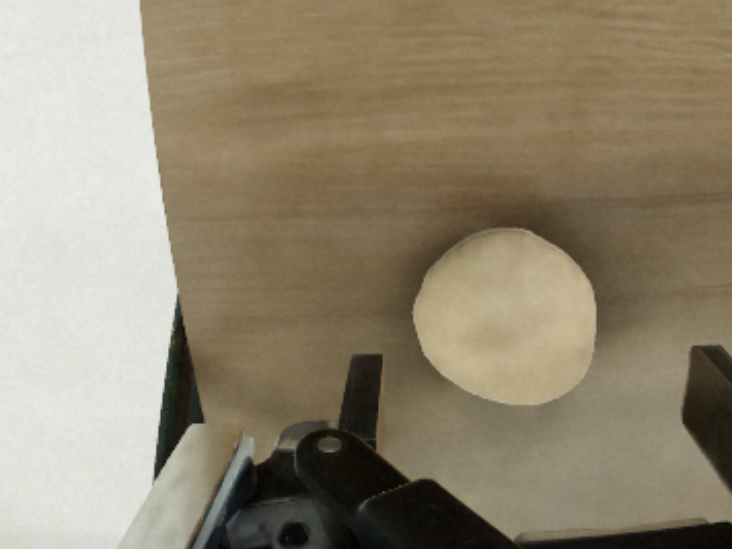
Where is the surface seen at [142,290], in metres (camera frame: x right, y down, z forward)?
(-0.341, 0.025, 1.034)

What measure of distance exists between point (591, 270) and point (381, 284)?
66mm

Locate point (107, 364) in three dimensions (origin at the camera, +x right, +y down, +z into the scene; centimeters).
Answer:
(-42.6, 14.8, 109.6)

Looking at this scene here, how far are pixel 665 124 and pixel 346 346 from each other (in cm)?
12.1

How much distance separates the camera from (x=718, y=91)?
0.603 feet

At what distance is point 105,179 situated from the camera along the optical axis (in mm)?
962

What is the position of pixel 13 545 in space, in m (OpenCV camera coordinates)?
(-0.778, 0.588, 1.324)

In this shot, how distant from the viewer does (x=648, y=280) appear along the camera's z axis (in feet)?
0.691

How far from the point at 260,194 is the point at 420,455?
0.356ft

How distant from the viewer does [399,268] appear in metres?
0.214

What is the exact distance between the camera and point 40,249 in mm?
1016

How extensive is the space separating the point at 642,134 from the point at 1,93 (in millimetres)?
979

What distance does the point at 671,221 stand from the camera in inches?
7.95

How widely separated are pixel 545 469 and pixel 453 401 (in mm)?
47

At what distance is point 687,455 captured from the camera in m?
0.240

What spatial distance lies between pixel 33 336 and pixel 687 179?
3.649ft

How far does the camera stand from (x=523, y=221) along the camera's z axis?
20.5cm

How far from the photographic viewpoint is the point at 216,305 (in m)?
0.222
